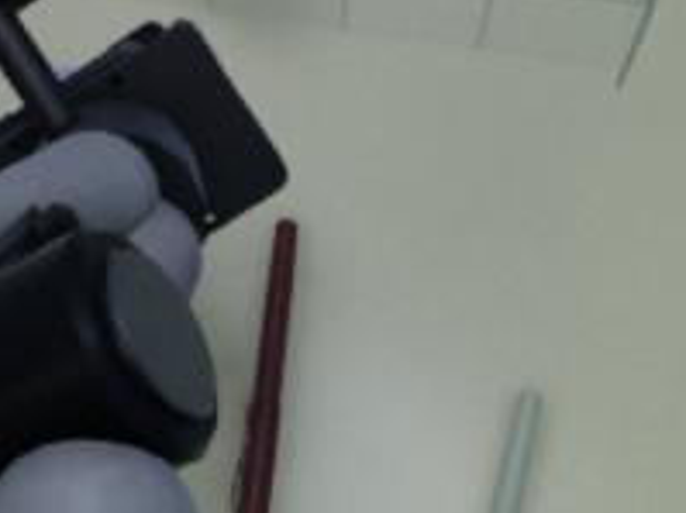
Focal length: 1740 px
In the comparison between the spot at x=81, y=318 and the dark red fountain pen seen at x=263, y=435, the closer to the camera is the spot at x=81, y=318.
Between the spot at x=146, y=129 and the spot at x=270, y=432, the object deeper in the scene is the spot at x=270, y=432.
A string stretched from the dark red fountain pen seen at x=263, y=435 to the spot at x=270, y=432 would measure 0.004m.
